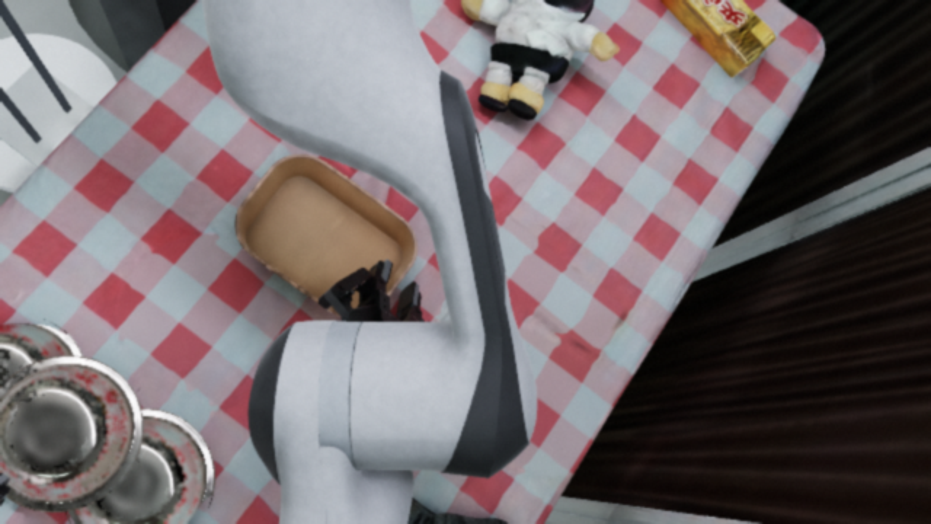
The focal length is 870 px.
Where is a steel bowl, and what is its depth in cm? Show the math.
Pixel: (74, 430)
Edges: (72, 355), (72, 510)
Apparent span = 510 − 355 = 155 px
Real span ≈ 13.3 cm
Distance = focal length × real span / apparent span = 870 × 13.3 / 155 = 74.7 cm
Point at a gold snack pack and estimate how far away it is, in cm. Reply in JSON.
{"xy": [725, 37], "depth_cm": 97.0}
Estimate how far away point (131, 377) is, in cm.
82.1
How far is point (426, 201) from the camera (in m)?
0.483
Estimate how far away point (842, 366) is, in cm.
81.8
